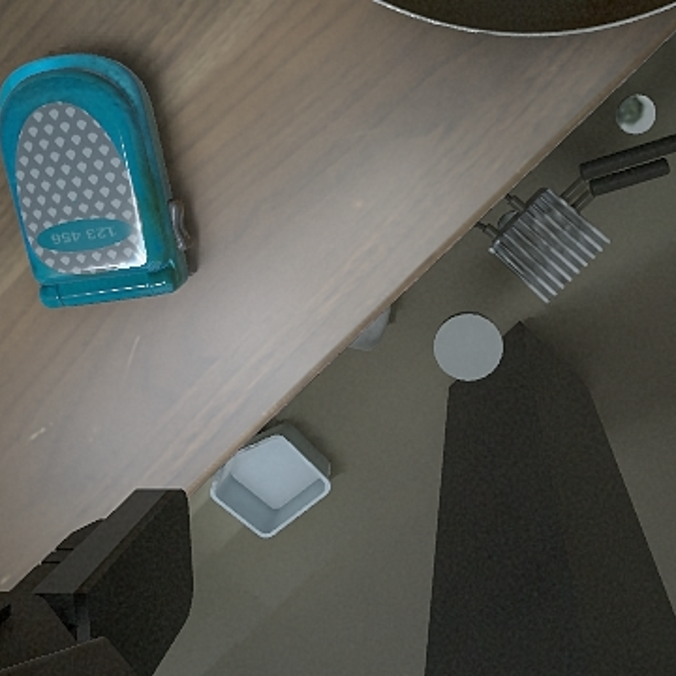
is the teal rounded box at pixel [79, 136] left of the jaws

Yep

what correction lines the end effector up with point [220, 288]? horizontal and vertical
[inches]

left: 3.9, up: 0.4

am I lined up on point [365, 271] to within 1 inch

Nope

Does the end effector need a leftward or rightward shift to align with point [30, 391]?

left

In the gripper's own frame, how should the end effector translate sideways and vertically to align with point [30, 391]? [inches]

left: 7.1, down: 1.3

